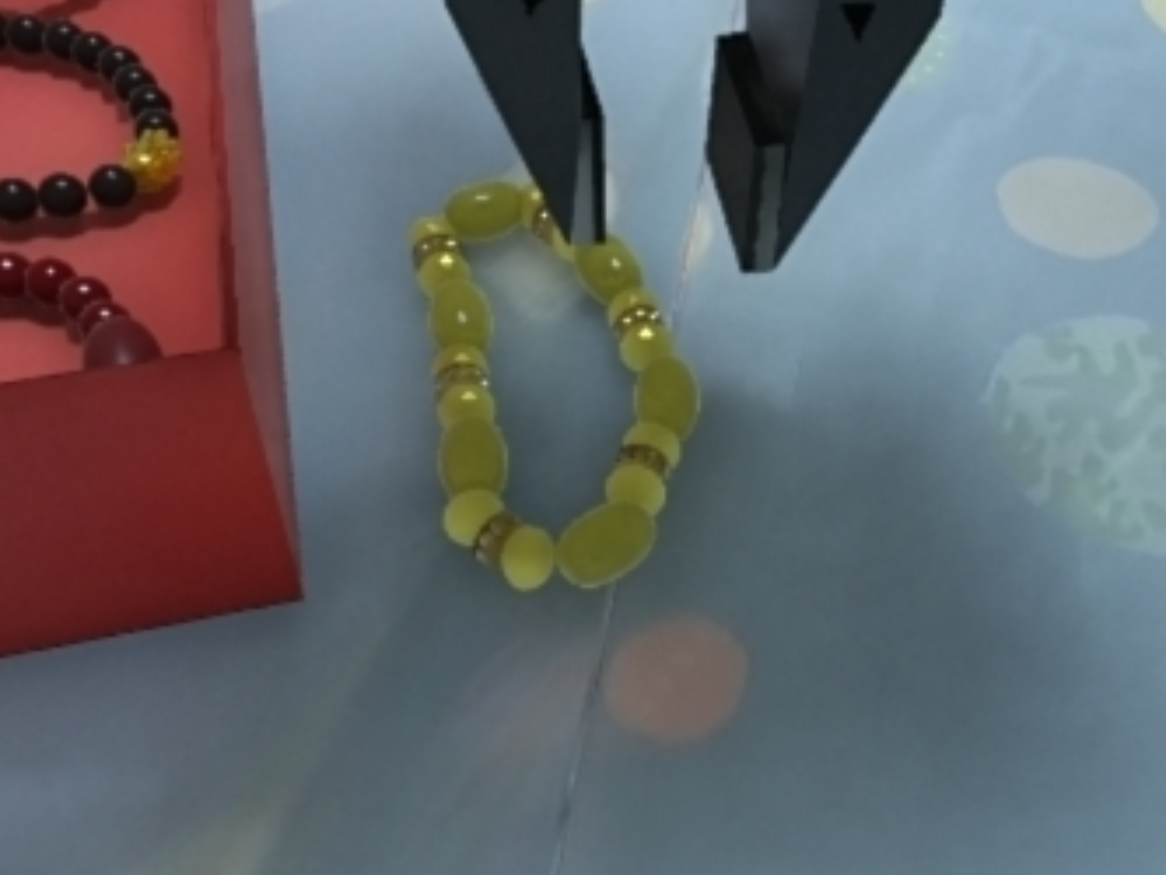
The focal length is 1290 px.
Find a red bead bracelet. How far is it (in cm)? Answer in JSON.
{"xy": [106, 337], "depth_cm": 19.6}
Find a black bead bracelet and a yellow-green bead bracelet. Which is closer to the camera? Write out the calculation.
Black bead bracelet: pixel (152, 134), depth ≈ 23.6 cm
Yellow-green bead bracelet: pixel (523, 558), depth ≈ 18.0 cm
Comparison: 18.0 < 23.6
Answer: yellow-green bead bracelet
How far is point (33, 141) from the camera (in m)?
0.25
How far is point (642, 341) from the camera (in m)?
0.21
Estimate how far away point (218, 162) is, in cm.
16.7
